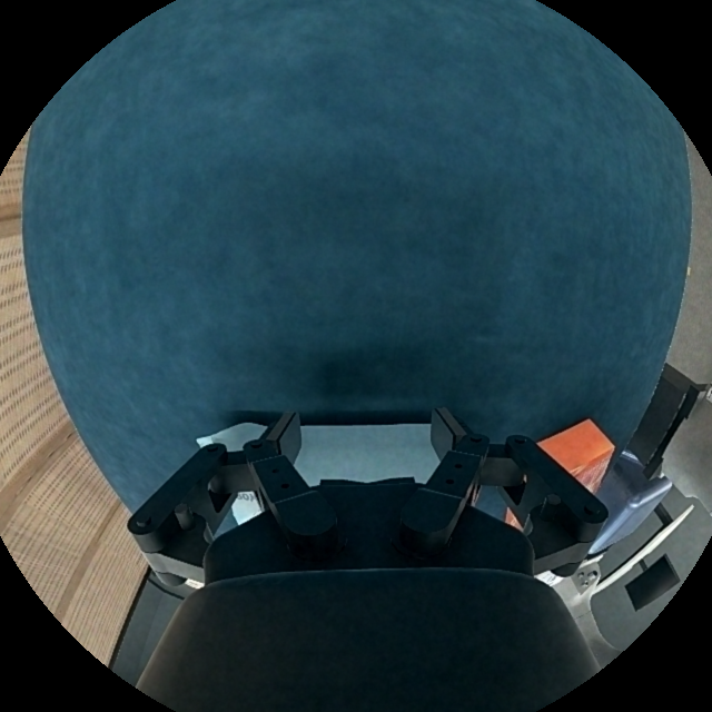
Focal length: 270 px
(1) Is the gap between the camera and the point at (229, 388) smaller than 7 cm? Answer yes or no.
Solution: no
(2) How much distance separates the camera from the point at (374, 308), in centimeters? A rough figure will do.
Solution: about 15 cm
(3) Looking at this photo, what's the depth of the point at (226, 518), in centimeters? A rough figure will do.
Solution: about 25 cm
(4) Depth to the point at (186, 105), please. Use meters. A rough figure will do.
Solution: about 0.10 m
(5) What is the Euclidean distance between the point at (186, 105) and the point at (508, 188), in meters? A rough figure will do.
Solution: about 0.20 m
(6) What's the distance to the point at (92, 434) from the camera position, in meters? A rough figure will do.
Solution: about 0.21 m
